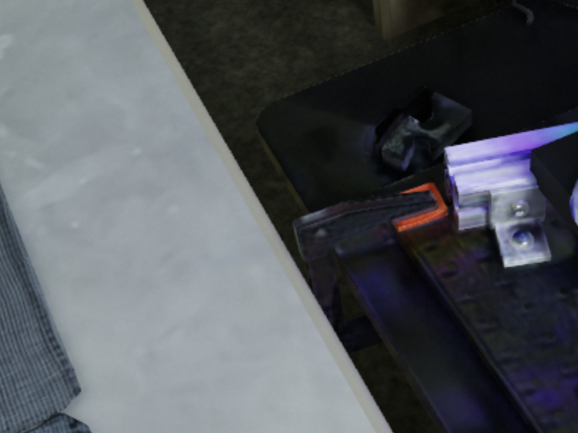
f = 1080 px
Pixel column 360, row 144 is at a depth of 81.3 cm.
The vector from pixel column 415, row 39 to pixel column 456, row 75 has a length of 118.6 cm.
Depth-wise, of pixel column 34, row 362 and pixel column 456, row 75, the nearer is pixel column 34, row 362.
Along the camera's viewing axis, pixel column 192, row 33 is 211.4 cm out.
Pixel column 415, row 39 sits 201.1 cm from the camera.
